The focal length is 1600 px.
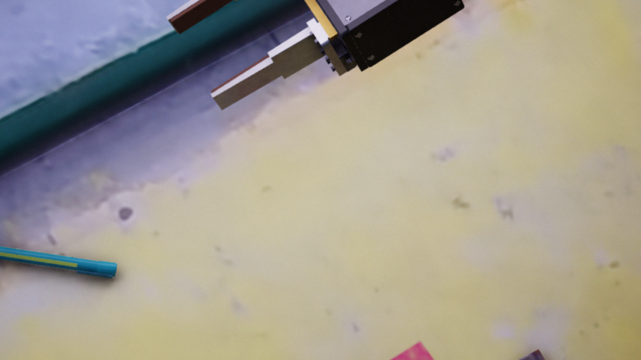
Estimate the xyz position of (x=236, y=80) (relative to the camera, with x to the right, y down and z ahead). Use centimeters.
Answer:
(-5.7, -6.7, 107.9)

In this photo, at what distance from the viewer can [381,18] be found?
1.054 meters

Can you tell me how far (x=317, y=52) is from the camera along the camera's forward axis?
1085 millimetres

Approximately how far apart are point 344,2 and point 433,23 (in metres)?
0.064

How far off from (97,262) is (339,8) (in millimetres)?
312

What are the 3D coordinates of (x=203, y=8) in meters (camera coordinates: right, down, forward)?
(-0.083, -0.121, 1.131)

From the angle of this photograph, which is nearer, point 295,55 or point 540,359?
point 295,55

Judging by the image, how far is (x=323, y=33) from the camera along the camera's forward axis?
1059 millimetres

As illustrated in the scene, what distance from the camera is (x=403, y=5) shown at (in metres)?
1.054

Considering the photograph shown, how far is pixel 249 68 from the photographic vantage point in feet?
3.546

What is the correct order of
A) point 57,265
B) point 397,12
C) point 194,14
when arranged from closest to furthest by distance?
point 397,12, point 194,14, point 57,265

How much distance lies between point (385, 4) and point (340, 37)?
1.63 inches

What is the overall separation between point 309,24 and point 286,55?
0.087 ft

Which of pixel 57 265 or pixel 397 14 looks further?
pixel 57 265

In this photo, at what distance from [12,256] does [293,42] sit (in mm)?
310

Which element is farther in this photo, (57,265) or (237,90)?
(57,265)

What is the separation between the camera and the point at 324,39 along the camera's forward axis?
1.056 meters

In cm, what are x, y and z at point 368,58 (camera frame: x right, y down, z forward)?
(3.3, -8.2, 107.6)

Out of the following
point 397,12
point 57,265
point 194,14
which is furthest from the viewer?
point 57,265

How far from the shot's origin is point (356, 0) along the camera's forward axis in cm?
106.0

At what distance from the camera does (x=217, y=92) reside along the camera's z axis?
1079 mm

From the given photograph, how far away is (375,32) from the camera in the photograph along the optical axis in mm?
1061

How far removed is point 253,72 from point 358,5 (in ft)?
0.279
